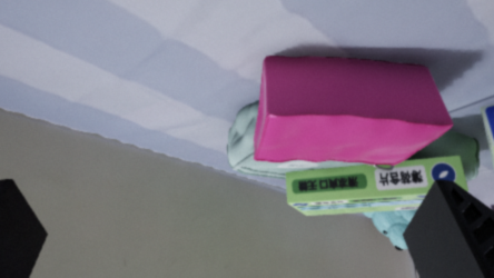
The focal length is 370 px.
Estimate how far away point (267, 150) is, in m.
0.225
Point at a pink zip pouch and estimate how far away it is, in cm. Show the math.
Location: (326, 128)
Opposite edges: (259, 105), (452, 120)
Size in the image = √((452 - 259)² + (120 - 105)²) = 194 px
Physical size ≈ 10.0 cm
Depth = focal length · physical size / size in the image = 370 · 10.0 / 194 = 19.1 cm
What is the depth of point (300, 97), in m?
0.193
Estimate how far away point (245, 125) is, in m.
0.269
